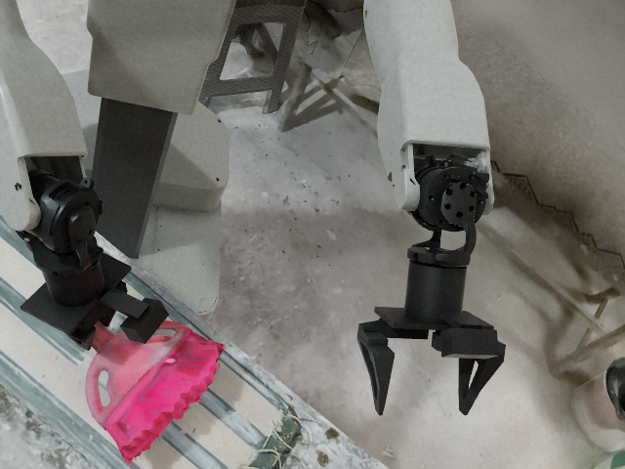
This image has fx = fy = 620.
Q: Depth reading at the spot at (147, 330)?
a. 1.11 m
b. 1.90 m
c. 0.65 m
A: c
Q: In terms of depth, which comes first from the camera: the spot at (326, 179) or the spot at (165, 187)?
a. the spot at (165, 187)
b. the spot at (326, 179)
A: a
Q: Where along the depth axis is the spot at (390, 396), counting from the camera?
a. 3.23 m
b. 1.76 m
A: b
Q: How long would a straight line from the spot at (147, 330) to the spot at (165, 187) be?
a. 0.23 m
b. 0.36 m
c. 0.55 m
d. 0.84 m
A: d
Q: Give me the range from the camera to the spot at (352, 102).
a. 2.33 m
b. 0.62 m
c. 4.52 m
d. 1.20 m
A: a
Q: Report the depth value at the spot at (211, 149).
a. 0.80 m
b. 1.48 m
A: b
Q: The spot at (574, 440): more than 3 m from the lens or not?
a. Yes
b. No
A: b
